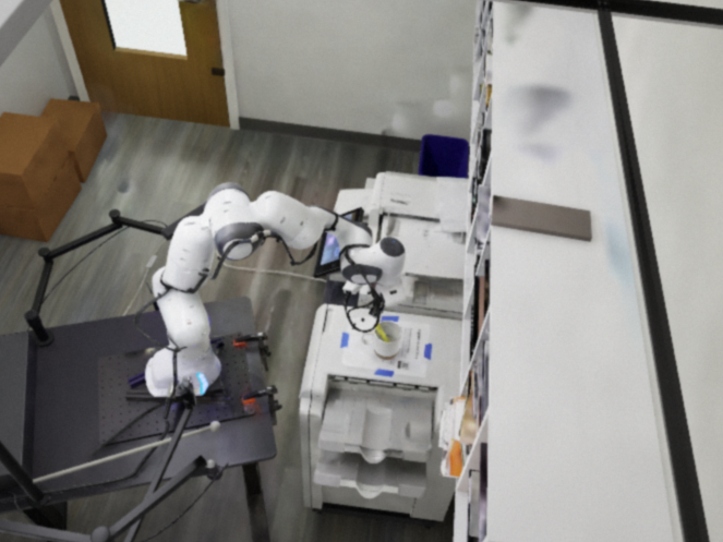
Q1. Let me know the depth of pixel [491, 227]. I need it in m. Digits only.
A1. 1.61

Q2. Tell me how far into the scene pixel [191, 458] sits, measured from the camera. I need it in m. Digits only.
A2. 2.02

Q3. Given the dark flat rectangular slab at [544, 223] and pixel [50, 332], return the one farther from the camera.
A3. pixel [50, 332]

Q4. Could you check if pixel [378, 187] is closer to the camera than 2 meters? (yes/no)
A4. no

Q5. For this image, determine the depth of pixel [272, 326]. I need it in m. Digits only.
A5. 3.56

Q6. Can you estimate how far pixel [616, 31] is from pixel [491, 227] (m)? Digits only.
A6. 0.76

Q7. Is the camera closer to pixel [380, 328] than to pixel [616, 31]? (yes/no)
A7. no

